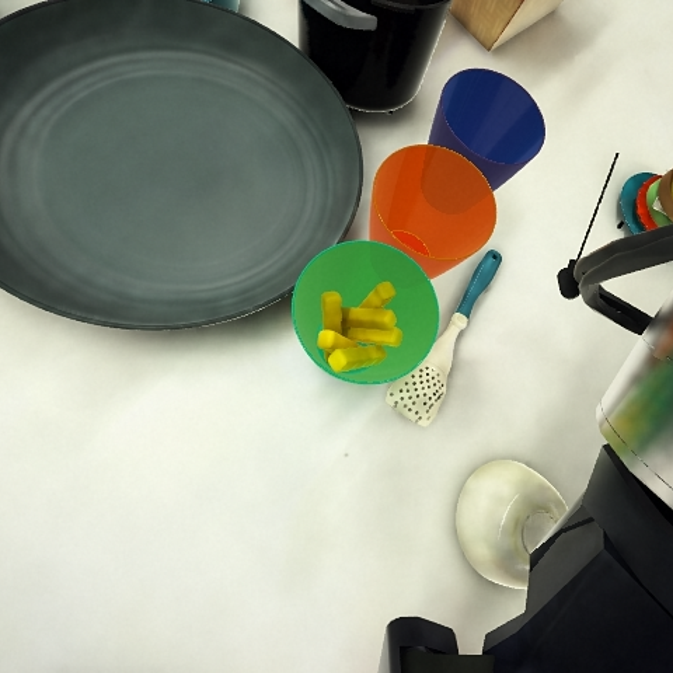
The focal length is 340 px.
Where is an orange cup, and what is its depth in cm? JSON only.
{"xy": [456, 218], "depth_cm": 24.1}
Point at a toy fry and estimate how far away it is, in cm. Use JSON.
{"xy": [397, 338], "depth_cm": 21.1}
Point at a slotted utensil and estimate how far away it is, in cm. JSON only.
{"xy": [440, 356], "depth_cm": 25.0}
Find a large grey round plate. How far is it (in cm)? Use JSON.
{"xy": [258, 146], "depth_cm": 26.0}
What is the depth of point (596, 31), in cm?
40.7
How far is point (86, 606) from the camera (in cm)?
18.0
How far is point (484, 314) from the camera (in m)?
0.279
